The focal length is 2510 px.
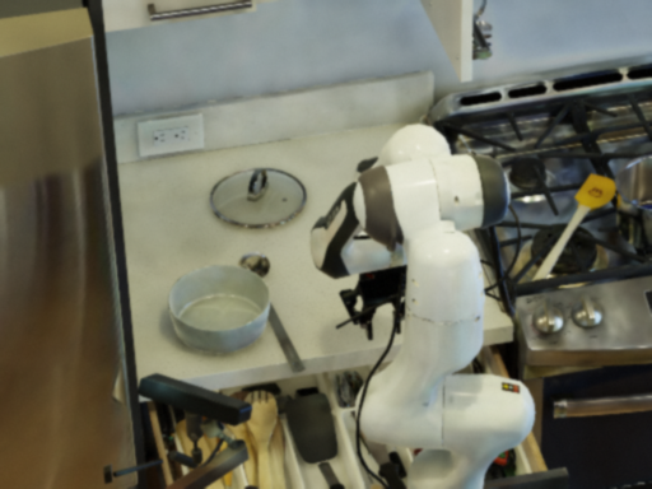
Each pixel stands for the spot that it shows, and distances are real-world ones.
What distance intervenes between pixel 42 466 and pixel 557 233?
3.508 feet

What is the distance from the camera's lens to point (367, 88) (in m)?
4.75

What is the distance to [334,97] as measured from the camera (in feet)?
15.57

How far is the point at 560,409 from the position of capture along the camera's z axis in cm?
438.6

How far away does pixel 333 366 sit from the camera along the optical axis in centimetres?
431.3

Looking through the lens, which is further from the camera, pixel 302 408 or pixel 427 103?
pixel 427 103

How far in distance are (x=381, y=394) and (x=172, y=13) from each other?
34.58 inches

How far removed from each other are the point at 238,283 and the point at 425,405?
88.2 centimetres

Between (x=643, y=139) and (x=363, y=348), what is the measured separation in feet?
2.72

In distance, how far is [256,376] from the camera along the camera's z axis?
14.075 ft

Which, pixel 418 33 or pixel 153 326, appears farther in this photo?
pixel 418 33

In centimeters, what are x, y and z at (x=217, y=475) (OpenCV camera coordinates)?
(-16.2, 34.3, 373.2)

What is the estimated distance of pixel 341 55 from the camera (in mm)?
4715

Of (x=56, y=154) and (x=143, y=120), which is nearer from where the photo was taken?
(x=56, y=154)

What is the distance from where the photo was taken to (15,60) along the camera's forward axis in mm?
3533

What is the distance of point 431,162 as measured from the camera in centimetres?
351.6

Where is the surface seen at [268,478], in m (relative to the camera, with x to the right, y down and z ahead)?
(-0.098, 0.393, 4.232)
